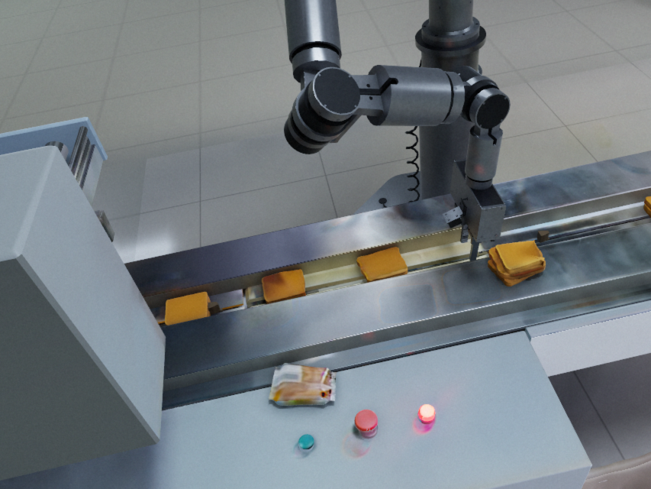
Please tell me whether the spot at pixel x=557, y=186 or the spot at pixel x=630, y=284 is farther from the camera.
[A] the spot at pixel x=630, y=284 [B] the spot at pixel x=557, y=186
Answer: B
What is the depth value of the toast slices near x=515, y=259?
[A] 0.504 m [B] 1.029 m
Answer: B
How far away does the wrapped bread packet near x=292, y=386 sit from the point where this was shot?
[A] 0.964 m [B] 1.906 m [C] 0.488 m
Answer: A
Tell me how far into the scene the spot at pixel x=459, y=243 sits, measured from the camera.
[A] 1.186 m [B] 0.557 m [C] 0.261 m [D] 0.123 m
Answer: A
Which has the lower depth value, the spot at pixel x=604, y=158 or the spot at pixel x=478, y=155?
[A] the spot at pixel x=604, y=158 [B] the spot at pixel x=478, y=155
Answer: B
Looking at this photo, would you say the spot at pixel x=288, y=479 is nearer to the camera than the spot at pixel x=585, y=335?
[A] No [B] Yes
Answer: B
